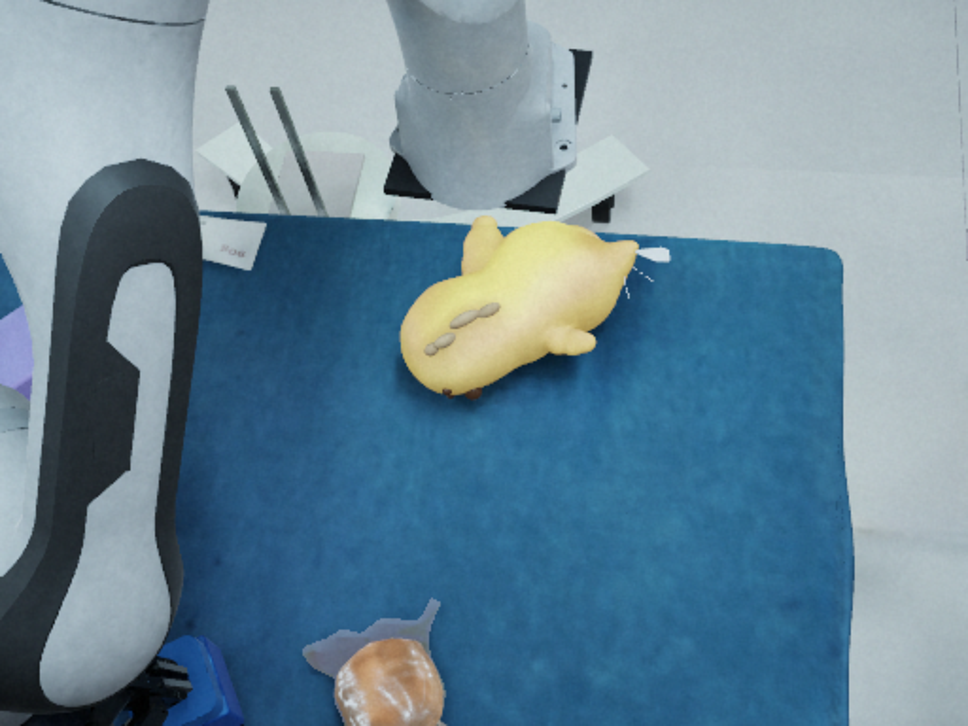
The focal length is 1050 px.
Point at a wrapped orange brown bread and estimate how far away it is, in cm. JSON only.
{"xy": [396, 660], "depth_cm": 78.1}
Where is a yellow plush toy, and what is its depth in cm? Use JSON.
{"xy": [481, 318], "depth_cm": 84.3}
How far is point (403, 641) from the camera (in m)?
0.789
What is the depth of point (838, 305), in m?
0.917
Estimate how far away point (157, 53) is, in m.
0.402
